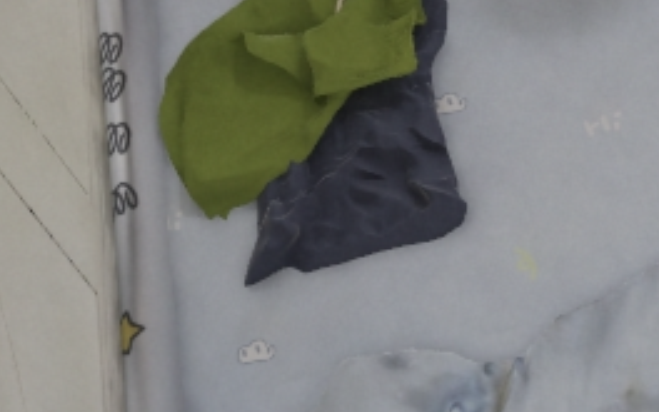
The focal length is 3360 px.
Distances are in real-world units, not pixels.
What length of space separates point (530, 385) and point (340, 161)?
454 mm

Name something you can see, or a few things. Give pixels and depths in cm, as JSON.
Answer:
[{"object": "green garment", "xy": [210, 118], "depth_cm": 461.8}]

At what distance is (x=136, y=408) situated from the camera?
4440 mm

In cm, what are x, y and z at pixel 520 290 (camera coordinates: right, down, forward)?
(24.8, 11.0, 435.9)

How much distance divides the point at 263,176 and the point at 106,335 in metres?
0.302

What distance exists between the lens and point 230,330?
446.3cm

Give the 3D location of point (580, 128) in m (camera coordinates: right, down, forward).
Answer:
(0.333, -0.103, 4.453)

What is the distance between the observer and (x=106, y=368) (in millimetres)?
4454

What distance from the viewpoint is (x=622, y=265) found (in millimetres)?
4331

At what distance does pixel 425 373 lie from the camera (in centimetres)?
429.9

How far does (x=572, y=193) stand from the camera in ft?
14.460

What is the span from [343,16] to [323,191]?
24.5 cm

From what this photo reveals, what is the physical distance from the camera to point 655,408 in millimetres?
4196

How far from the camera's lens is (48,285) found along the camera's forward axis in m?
4.303
